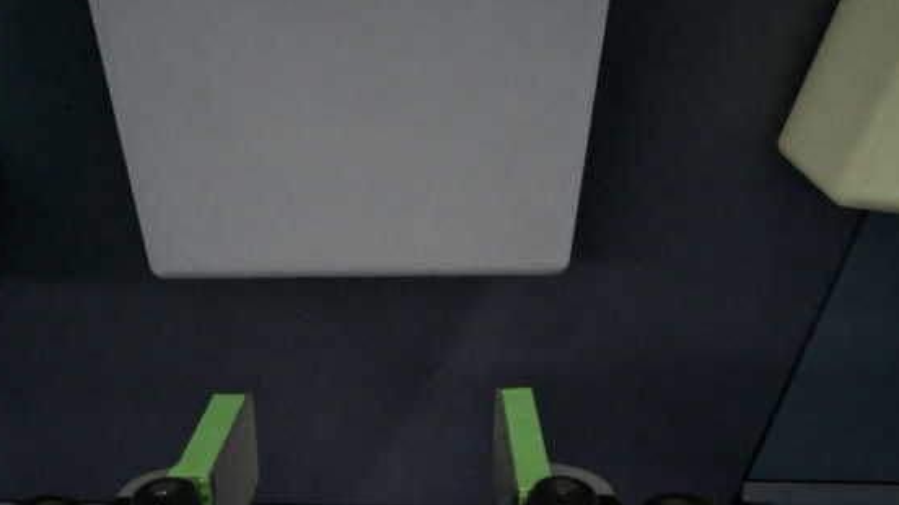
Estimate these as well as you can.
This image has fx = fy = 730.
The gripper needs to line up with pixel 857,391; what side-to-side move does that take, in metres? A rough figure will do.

I'd say 0.16 metres to the right.

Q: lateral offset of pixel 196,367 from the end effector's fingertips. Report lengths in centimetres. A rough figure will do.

6 centimetres to the left, more or less.

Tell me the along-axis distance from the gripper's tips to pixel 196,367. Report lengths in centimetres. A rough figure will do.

5 centimetres along the approach axis.

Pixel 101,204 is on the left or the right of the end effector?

For pixel 101,204, it's left.

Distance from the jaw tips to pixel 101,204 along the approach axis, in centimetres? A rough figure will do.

3 centimetres in the pointing direction.

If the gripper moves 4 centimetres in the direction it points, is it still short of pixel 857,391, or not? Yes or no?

yes

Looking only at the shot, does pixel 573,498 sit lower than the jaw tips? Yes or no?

Yes.

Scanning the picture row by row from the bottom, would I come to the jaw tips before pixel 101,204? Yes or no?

Yes.

